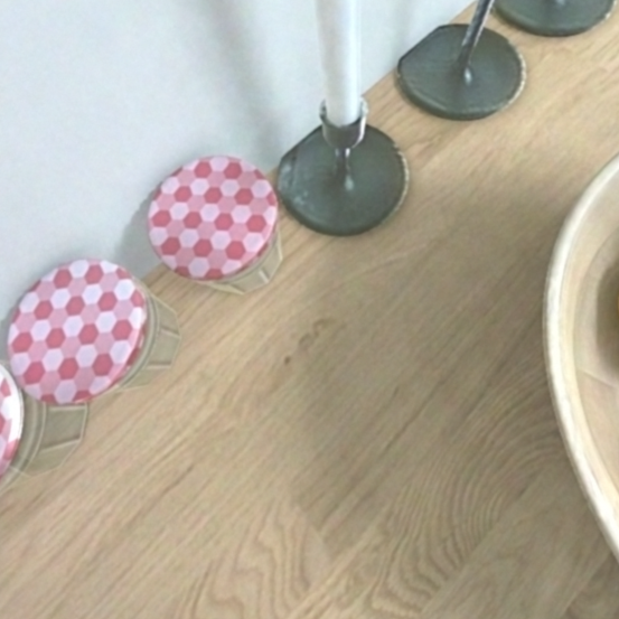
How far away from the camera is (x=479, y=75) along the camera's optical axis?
0.347 metres

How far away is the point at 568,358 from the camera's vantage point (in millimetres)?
222

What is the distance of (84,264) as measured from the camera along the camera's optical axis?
0.832 feet

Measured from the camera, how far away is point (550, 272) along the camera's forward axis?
213 millimetres

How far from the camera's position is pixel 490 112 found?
0.344m

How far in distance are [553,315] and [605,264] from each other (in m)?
0.085

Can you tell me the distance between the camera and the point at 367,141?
347mm

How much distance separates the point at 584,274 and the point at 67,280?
0.318 m

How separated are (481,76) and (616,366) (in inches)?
10.30

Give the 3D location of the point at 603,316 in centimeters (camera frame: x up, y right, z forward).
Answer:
(0.5, 18.0, 27.2)

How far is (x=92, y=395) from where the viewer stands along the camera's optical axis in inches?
9.64

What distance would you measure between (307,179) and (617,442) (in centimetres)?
26.9

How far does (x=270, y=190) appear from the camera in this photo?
252 mm

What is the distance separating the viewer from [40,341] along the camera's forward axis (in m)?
0.249

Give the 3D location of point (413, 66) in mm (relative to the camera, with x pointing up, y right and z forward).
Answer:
(246, 100, 355)

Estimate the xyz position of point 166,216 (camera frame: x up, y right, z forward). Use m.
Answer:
(0.068, -0.099, 0.255)

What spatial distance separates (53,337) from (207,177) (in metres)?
0.139
